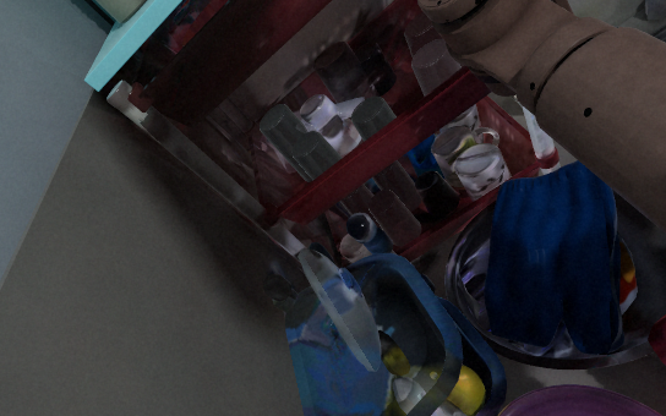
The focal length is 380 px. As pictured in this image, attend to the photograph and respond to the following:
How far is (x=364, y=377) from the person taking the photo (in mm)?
427

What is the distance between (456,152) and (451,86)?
213mm

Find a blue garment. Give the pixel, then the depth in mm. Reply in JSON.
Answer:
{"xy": [531, 261], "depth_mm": 526}

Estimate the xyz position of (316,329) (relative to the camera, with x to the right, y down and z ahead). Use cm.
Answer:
(-2.6, 17.0, 48.3)

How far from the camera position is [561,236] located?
53.7 cm

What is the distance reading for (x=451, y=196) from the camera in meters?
0.734

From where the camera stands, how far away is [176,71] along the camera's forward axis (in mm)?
411

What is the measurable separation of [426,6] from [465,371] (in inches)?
14.70

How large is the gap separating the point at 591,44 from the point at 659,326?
29.3 cm

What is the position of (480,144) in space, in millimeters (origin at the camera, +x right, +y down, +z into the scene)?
(246, -95, 689)

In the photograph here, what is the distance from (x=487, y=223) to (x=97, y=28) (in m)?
0.680

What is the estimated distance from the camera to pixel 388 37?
714 mm

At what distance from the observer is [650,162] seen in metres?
0.218

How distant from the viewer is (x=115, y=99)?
39.5cm

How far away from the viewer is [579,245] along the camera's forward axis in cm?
51.4
